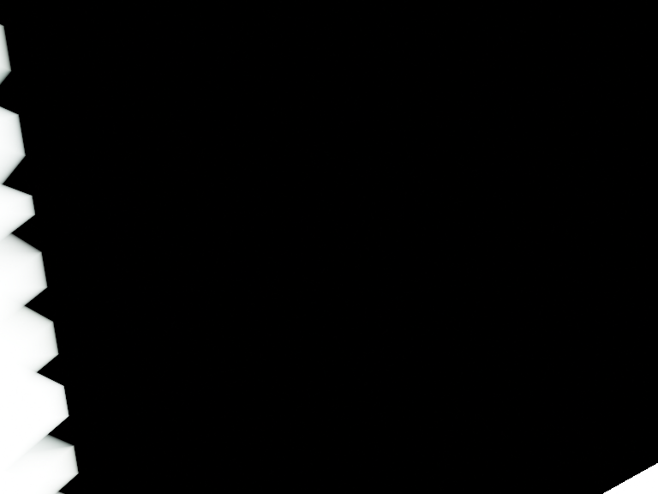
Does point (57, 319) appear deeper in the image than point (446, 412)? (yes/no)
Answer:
no
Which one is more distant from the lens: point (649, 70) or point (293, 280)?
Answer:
point (649, 70)
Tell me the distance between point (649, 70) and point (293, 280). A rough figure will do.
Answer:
1.5 m
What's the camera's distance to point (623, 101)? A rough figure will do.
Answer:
2.3 m
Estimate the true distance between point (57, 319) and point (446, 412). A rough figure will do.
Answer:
1.4 m
